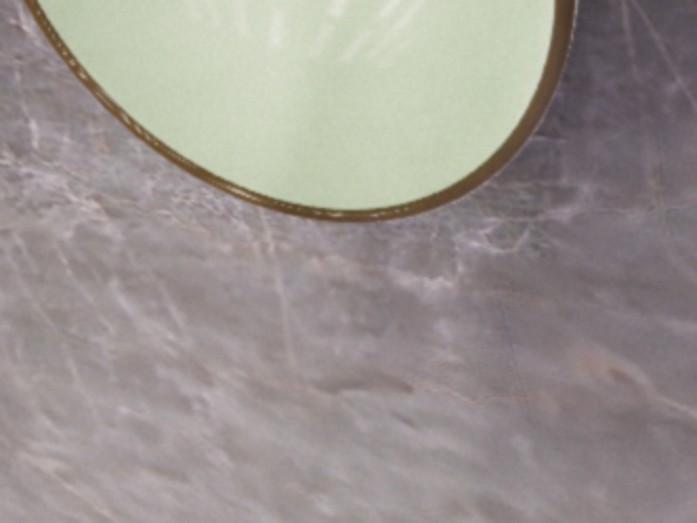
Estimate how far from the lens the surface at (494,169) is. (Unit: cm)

About 22.0 cm.

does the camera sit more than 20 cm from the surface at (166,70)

Yes.

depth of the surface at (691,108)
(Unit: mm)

About 257 mm.

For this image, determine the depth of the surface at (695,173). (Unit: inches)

About 10.5 in.

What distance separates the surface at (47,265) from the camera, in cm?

About 41.1 cm.

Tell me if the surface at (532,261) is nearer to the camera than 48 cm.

Yes.

